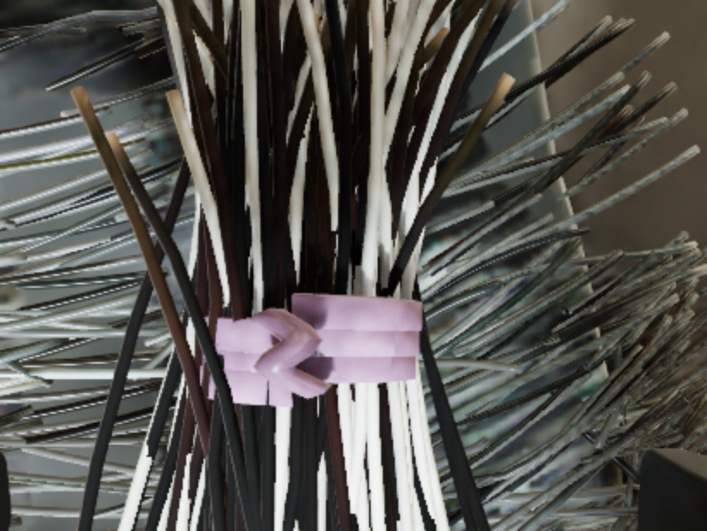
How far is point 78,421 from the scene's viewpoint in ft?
0.43

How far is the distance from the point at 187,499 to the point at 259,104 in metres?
0.05

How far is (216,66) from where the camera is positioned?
9.8cm

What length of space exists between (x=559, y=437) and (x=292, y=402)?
5.8cm

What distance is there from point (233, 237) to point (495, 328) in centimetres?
5.7

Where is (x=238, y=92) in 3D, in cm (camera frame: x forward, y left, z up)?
(9.3, 1.5, 2.3)

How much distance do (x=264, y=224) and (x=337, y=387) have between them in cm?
2.4

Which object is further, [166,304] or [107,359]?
[107,359]

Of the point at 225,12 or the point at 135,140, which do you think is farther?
the point at 135,140

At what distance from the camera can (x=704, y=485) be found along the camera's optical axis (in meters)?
0.06

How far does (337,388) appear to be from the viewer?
93mm

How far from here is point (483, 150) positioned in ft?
0.46

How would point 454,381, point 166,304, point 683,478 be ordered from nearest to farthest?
point 683,478
point 166,304
point 454,381

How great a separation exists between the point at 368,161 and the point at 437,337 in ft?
0.17

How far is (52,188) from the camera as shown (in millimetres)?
137

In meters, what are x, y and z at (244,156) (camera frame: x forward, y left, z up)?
(0.093, 0.015, 0.015)

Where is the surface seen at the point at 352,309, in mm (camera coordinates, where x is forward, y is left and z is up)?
(89, 0, -6)

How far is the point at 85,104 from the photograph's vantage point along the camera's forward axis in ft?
0.30

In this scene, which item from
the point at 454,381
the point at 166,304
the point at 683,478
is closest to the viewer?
the point at 683,478

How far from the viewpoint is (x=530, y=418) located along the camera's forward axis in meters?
0.12

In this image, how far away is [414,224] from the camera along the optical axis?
3.84 inches

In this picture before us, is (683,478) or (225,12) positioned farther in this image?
(225,12)
